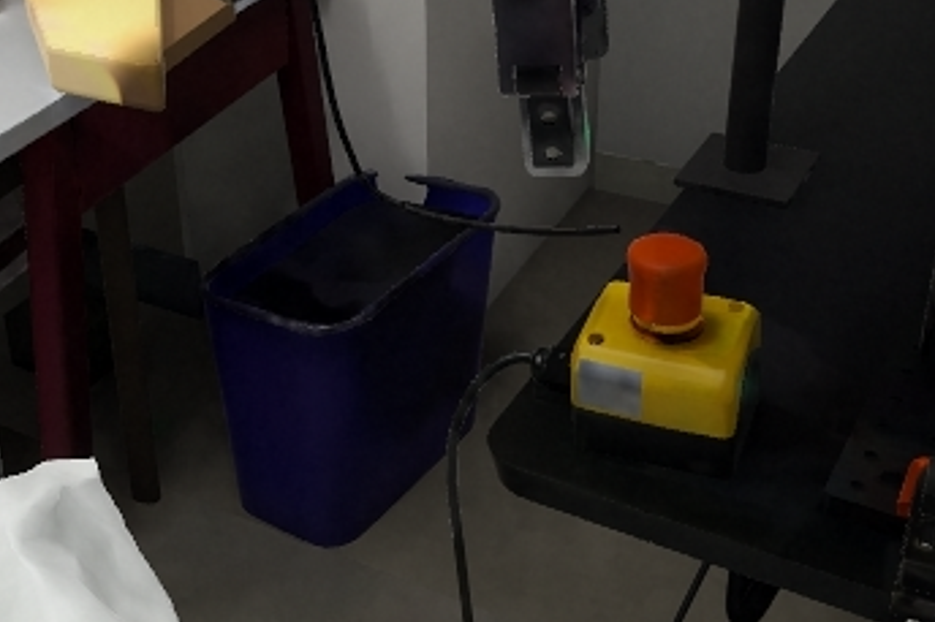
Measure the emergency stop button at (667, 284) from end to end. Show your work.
Real span ≈ 4.4 cm
Opposite edges: (667, 234), (667, 325)
Span in pixels = 325 - 234 = 91 px
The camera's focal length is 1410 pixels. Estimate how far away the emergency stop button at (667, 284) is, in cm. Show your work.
Distance = focal length · real span / span in pixels = 1410 · 4.4 / 91 = 68.2 cm
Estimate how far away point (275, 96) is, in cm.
207.6
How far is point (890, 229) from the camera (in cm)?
87.4
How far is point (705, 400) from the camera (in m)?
0.660
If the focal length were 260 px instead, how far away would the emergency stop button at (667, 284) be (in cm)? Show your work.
Distance = focal length · real span / span in pixels = 260 · 4.4 / 91 = 12.6 cm
